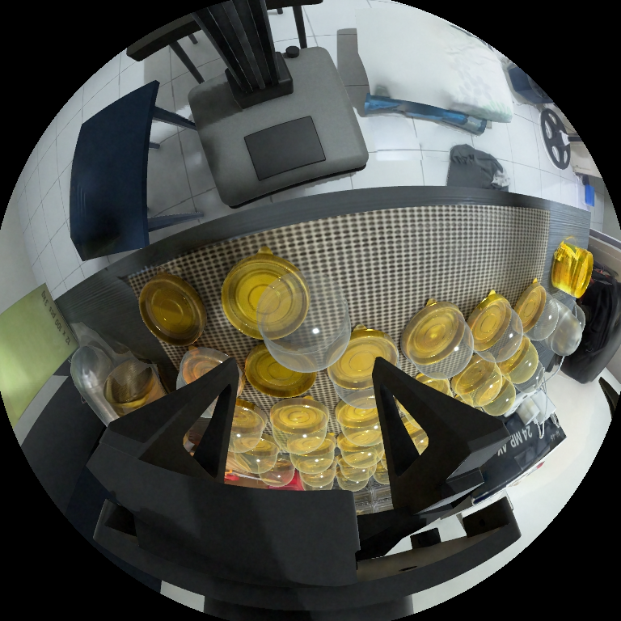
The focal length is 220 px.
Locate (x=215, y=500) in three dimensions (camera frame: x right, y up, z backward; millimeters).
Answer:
(-20, -39, -31)

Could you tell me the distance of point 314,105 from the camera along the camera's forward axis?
1.420ft

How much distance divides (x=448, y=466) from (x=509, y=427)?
459 millimetres

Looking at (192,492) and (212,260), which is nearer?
(192,492)

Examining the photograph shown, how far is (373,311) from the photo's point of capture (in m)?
0.18

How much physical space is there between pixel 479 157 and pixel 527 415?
1.00 meters

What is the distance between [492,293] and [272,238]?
21.3 cm

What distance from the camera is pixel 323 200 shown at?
0.14m

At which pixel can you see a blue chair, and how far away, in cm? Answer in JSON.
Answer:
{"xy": [120, 178], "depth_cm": 31.0}

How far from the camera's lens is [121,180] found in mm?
314

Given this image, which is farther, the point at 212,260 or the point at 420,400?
the point at 212,260

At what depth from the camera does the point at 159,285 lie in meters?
0.15

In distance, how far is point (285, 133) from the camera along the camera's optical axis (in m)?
0.47

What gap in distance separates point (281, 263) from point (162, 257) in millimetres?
101

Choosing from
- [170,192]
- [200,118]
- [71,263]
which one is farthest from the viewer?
[71,263]

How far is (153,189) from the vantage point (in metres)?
0.66

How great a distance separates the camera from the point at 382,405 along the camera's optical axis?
9.8 cm

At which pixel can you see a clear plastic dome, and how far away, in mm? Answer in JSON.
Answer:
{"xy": [304, 317], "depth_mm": 123}

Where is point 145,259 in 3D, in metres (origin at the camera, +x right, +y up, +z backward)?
(-0.140, 0.043, -0.148)
